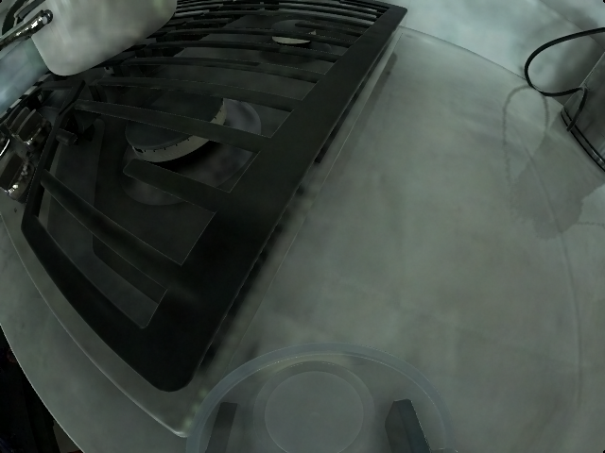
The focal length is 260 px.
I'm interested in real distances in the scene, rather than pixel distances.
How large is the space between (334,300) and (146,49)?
30.9cm

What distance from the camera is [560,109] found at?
250 millimetres

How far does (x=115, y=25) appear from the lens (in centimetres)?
15.7

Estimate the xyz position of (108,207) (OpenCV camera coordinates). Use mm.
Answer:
(-163, -16, 175)

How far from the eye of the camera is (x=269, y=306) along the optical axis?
0.408ft

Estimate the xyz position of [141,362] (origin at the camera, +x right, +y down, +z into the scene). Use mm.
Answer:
(-55, 47, 68)

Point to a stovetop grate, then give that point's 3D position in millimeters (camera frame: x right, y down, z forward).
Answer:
[167,352], at (-45, 42, 71)

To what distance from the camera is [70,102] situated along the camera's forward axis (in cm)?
15.8

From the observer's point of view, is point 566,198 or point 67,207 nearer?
point 67,207

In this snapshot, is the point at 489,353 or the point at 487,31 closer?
the point at 489,353

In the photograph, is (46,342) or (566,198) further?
(566,198)

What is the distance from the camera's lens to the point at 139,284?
0.478 feet

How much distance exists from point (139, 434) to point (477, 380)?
185 millimetres

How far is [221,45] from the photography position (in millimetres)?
178

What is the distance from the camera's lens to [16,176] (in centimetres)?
13.1

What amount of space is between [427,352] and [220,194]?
0.124 metres

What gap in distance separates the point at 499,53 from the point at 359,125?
370 millimetres

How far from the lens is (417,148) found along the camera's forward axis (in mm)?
177
